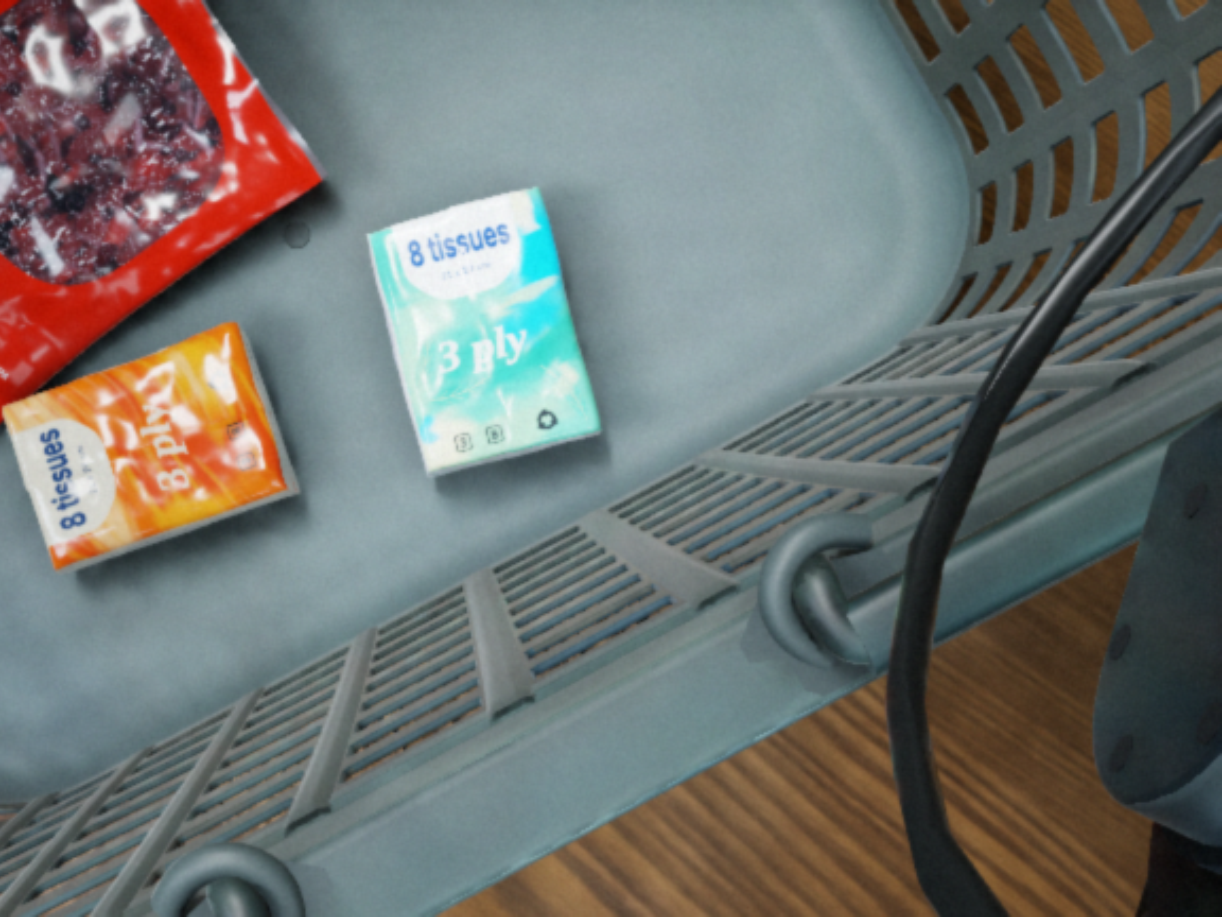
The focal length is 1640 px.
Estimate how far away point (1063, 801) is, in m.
0.49
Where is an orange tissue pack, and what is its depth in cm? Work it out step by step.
Location: (168, 463)
Opposite edges: (25, 490), (271, 405)
Size in the image = √((271 - 25)² + (490 - 405)²) = 260 px
Real size ≈ 7.4 cm
Distance from the camera = focal length × real size / size in the image = 1640 × 7.4 / 260 = 46.7 cm
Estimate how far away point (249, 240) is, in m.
0.49
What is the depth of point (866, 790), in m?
0.50
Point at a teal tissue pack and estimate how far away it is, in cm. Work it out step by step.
Location: (478, 398)
Opposite edges: (450, 206), (514, 455)
Size in the image = √((514 - 450)² + (455 - 206)²) = 257 px
Real size ≈ 7.2 cm
Distance from the camera = focal length × real size / size in the image = 1640 × 7.2 / 257 = 45.9 cm
